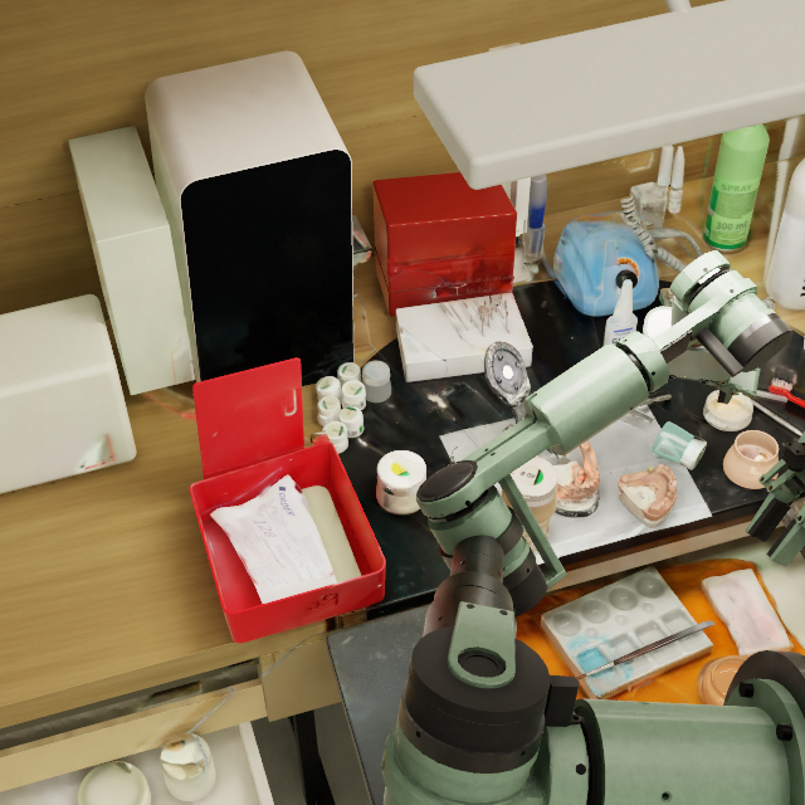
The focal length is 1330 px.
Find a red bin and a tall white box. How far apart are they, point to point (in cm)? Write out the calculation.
Red bin: at (243, 413), depth: about 149.4 cm
Tall white box: at (108, 191), depth: about 154.5 cm
Offset in the image plane: about 30.3 cm
Depth offset = 154.5 - 149.4 = 5.1 cm
Distance = sqrt(offset in the image plane^2 + depth offset^2) = sqrt(30.3^2 + 5.1^2) = 30.7 cm
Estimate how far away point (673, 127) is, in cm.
101.8
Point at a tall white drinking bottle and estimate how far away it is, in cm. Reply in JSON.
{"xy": [803, 223], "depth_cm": 166.5}
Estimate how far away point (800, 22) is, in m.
1.087
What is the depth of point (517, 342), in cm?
170.2
